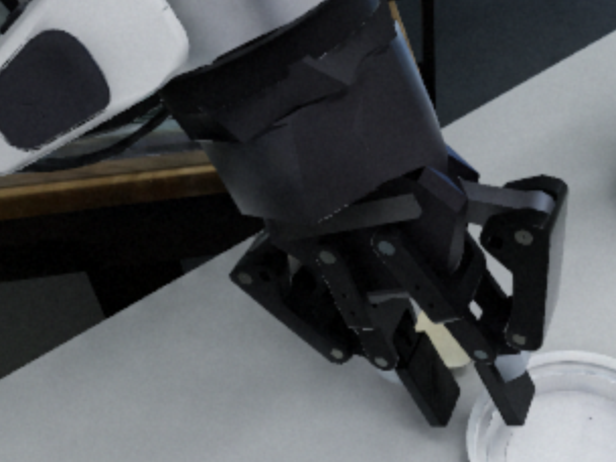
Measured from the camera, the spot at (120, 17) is 21.8cm away.
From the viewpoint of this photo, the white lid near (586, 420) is 34.3cm away.
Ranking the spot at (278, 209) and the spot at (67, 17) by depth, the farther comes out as the spot at (278, 209).
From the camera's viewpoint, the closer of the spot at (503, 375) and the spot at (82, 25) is the spot at (82, 25).
